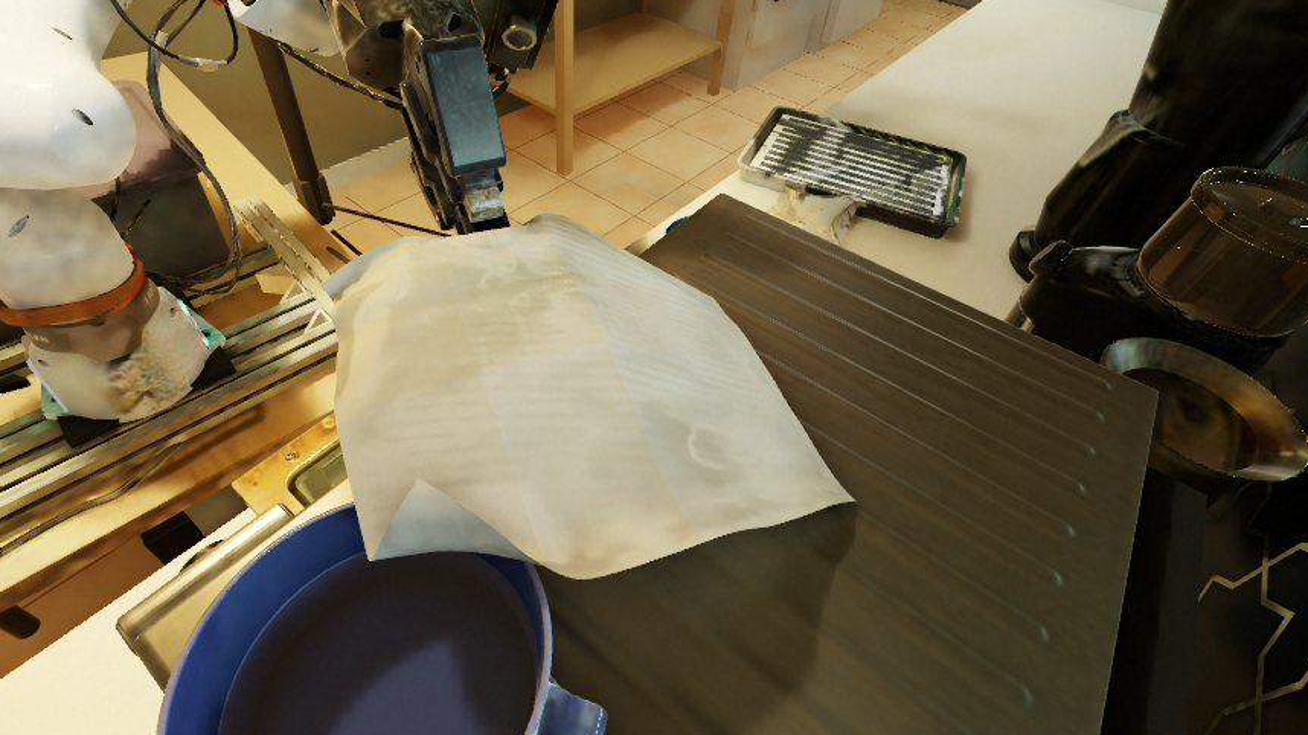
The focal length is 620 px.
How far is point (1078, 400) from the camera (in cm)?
34.7
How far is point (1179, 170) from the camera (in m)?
0.67
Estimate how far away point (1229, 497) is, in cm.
53.4
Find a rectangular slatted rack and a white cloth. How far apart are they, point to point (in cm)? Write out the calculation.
Rectangular slatted rack: at (816, 165), depth ≈ 97.5 cm
White cloth: at (447, 430), depth ≈ 22.8 cm
Offset across the image ≈ 44.9 cm
Depth offset = 97.5 - 22.8 = 74.7 cm
Distance = √(offset across the image² + depth offset²) = √(44.9² + 74.7²) = 87.2 cm
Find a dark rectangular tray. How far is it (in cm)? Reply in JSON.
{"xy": [950, 211], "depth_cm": 92.6}
